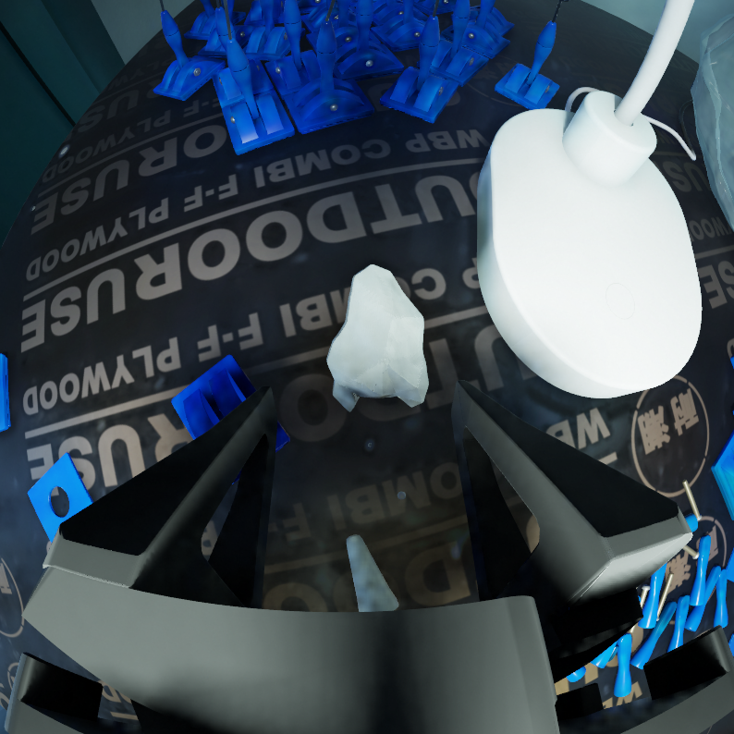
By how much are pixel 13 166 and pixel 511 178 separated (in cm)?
53.3

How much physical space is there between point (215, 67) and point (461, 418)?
10.52 inches

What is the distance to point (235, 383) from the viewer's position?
15.1 centimetres

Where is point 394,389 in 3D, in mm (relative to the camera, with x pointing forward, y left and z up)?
(141, -10, -8)

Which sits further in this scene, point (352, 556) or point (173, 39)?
point (173, 39)

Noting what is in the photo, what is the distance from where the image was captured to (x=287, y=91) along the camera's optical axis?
18.4 cm

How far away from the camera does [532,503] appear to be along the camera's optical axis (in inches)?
2.51

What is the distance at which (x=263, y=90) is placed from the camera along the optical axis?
18.5cm

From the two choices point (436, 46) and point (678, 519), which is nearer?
point (678, 519)

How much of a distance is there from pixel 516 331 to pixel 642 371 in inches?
2.26

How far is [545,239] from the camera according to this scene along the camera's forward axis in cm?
14.0

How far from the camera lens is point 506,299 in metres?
0.141

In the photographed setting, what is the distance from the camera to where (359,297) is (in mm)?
147

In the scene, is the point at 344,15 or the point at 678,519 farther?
the point at 344,15

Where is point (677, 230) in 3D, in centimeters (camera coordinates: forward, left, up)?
(14.5, -16.1, 6.9)

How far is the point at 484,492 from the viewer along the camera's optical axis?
0.322ft

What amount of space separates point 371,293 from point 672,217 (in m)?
0.167
